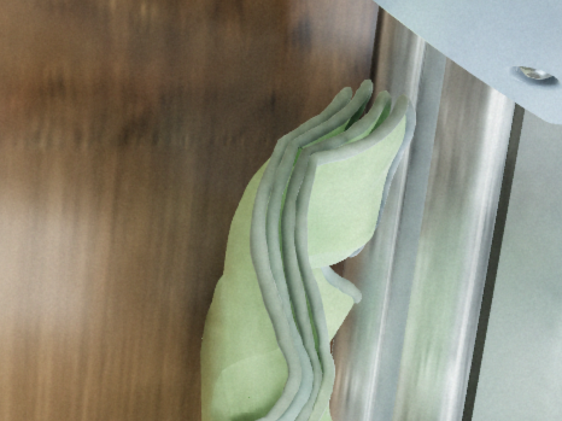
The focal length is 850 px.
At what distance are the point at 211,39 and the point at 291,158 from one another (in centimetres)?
5.8

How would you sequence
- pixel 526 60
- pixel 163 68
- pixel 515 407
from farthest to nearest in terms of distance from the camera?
pixel 515 407
pixel 163 68
pixel 526 60

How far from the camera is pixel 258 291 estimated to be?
0.123 metres

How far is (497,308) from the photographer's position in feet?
0.689

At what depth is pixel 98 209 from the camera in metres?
0.170

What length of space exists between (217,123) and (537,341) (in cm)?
9.1

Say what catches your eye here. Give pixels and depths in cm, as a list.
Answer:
- green cloth [269,345]: 11.8 cm

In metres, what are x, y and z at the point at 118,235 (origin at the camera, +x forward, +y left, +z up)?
(0.175, 0.033, -0.005)

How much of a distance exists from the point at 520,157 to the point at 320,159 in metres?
0.084

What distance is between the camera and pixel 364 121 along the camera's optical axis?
142mm

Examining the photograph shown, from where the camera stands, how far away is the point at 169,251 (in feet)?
0.609

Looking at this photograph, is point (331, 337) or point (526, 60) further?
point (331, 337)

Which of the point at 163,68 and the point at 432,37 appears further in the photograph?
the point at 163,68

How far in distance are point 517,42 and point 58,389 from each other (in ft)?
0.416

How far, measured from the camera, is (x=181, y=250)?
0.617 ft

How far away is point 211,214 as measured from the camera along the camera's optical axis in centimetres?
19.2

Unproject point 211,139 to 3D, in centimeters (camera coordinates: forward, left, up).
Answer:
(18.8, 1.5, 1.6)

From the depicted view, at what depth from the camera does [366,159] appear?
0.148m
